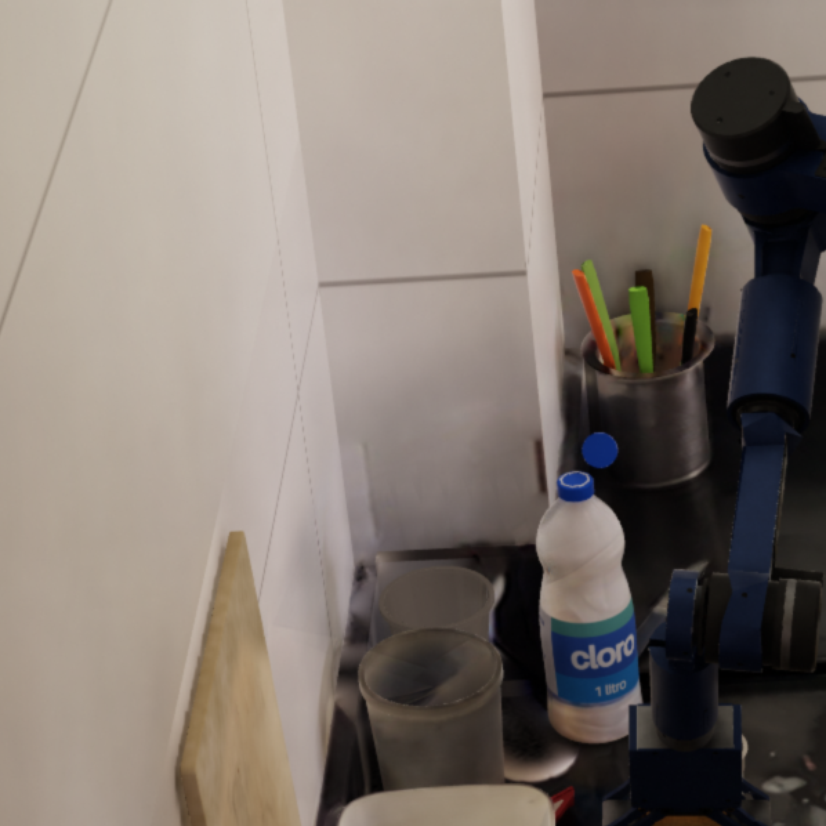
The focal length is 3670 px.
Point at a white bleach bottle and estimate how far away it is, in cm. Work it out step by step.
Position in the image: (578, 649)
Endpoints: (540, 624), (633, 615)
Apparent size = √((633 − 540)² + (624 − 615)²) = 93 px
True size ≈ 7.9 cm
Depth = focal length × true size / apparent size = 3670 × 7.9 / 93 = 311.8 cm
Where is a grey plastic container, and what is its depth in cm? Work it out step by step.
Position in the image: (419, 680)
Endpoints: (369, 711), (501, 703)
Apparent size = √((501 − 369)² + (711 − 703)²) = 132 px
True size ≈ 10.8 cm
Depth = focal length × true size / apparent size = 3670 × 10.8 / 132 = 300.3 cm
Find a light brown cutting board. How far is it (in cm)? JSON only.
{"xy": [242, 727], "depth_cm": 248.1}
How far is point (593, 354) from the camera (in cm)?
343.7
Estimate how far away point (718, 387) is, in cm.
351.4
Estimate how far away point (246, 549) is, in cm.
255.5
